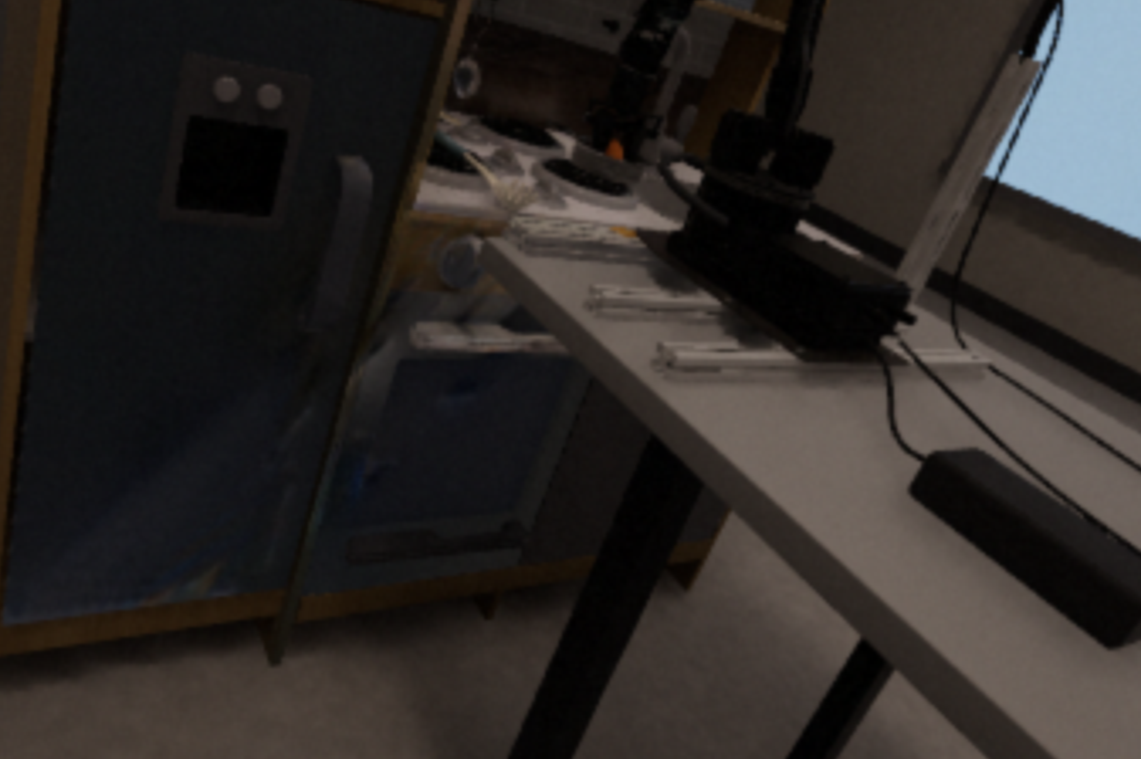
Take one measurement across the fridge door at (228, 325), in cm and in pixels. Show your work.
Actual size ~ 28.9 cm
Endpoints: (41, 279), (348, 356)
Size in the image = sqrt((348 - 41)**2 + (356 - 279)**2) = 317 px
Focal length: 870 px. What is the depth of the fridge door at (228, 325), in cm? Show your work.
Depth = focal length * actual size / size in the image = 870 * 28.9 / 317 = 79.3 cm
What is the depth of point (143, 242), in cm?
72.8
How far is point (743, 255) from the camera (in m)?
0.71
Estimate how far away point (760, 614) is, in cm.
140.6
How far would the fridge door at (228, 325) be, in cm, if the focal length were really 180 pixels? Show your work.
Depth = focal length * actual size / size in the image = 180 * 28.9 / 317 = 16.4 cm
